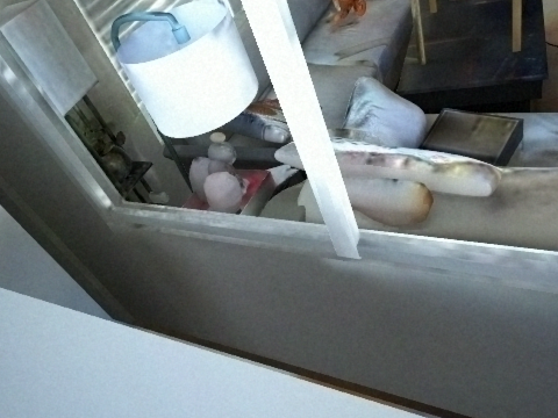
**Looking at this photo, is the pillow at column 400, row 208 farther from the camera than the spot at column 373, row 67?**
No

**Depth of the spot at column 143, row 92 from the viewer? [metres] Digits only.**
1.37

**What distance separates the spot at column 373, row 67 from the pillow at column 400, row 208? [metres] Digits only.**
1.51

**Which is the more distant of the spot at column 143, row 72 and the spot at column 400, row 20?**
spot at column 400, row 20

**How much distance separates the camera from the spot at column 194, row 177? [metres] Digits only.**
1.83

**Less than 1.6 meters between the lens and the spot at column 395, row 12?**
No

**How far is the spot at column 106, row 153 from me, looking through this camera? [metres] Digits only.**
1.99

